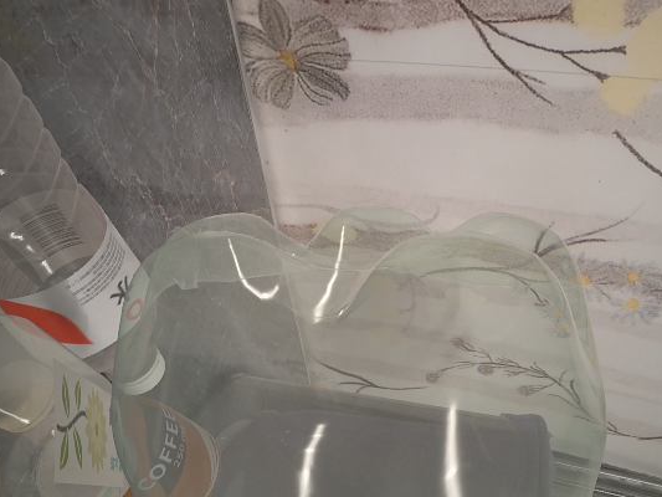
[request] Does the camera see the spot at (348, 116) at a greater distance than the spot at (612, 399)?
[reply] nope
[request] How much distance separates the camera from the spot at (375, 62)? Tell me briefly.
[reply] About 0.475m.
[request] Guess how far the spot at (488, 200) is from the lens. Tell me briefly.
[reply] Close to 0.546m.
